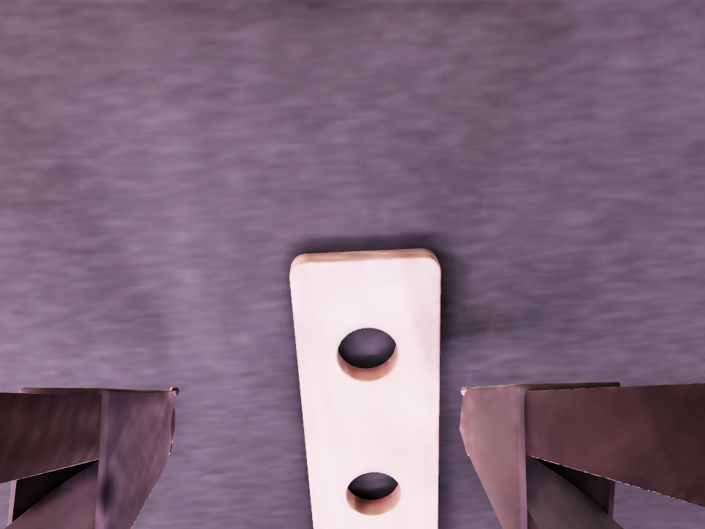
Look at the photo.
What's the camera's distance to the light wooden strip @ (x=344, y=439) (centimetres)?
Around 13.5 cm.
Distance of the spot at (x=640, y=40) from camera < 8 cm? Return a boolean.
False
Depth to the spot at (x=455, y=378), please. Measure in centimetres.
13.7 cm from the camera.
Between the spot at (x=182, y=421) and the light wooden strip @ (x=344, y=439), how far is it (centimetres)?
That's roughly 3.7 cm.
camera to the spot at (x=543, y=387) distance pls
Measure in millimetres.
It's about 89 mm away.
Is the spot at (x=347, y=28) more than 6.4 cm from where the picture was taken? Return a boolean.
True
